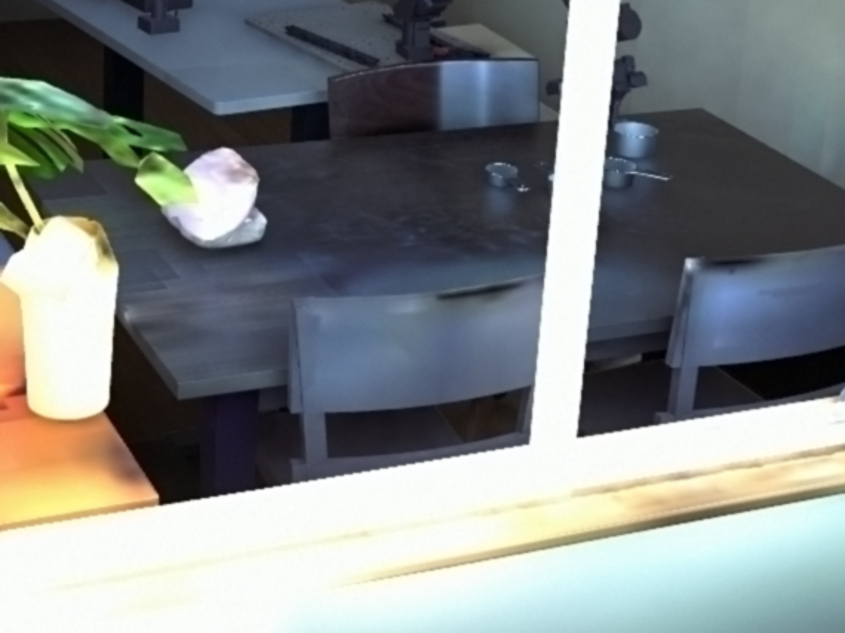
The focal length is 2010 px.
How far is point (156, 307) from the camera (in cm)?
298.2
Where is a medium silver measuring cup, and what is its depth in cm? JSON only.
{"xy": [626, 172], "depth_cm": 360.6}
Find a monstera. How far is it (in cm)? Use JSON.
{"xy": [74, 343], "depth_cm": 258.1}
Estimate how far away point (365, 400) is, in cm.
283.6
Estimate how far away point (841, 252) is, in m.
3.075
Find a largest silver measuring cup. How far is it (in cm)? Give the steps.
Pixel: (630, 140)
Edges: (612, 133), (655, 146)
Apparent size = sqrt((655 - 612)^2 + (146 - 133)^2) = 45 px
Real size: about 8.4 cm
Distance = focal length * real size / apparent size = 2010 * 8.4 / 45 = 375.2 cm
